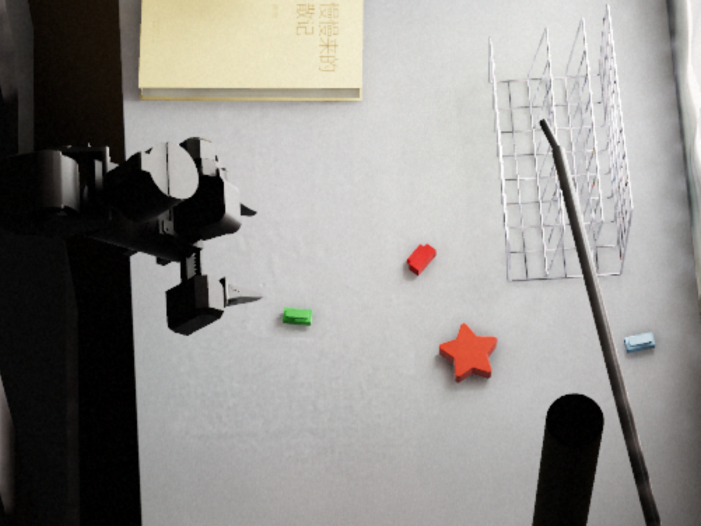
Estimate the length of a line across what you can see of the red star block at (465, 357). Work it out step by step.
Physical span ≈ 5.7 cm
Edges: (461, 381), (471, 328)
Apparent span = √((471 - 461)² + (381 - 328)²) = 54 px
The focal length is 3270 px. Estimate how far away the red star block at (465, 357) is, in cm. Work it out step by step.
Depth = focal length × physical span / apparent span = 3270 × 5.7 / 54 = 345.2 cm
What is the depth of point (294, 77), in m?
3.527
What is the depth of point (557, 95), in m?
3.543
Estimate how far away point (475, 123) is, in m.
3.534
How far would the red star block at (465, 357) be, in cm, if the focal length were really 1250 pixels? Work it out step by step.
Depth = focal length × physical span / apparent span = 1250 × 5.7 / 54 = 131.9 cm
